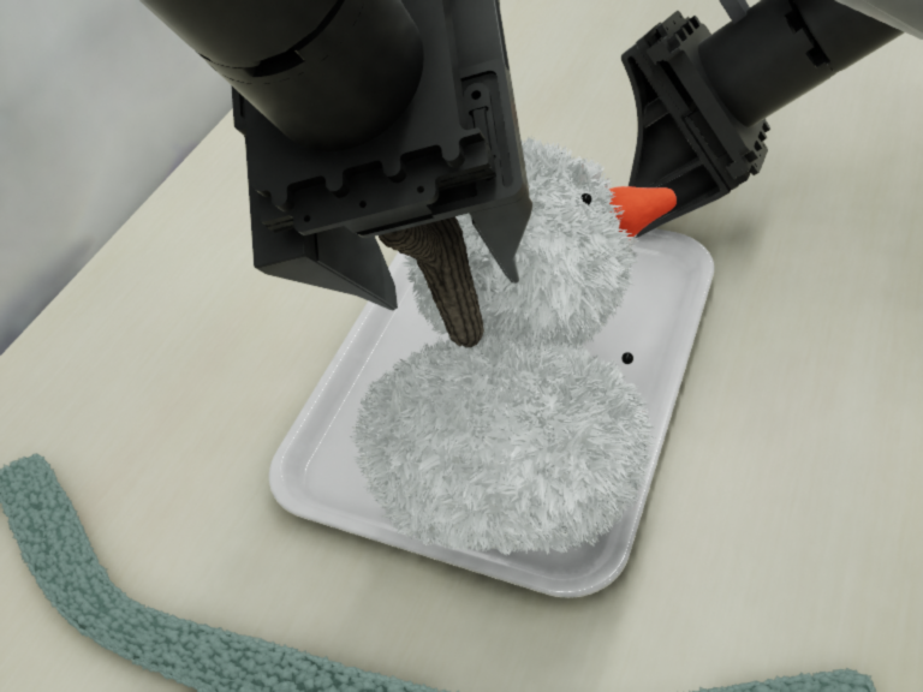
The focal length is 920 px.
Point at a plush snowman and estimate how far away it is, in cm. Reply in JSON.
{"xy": [457, 452], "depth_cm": 34.9}
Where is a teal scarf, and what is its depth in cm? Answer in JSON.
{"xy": [227, 656], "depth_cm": 42.4}
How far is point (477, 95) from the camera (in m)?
0.31
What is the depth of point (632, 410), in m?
0.38
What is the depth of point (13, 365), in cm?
58.6
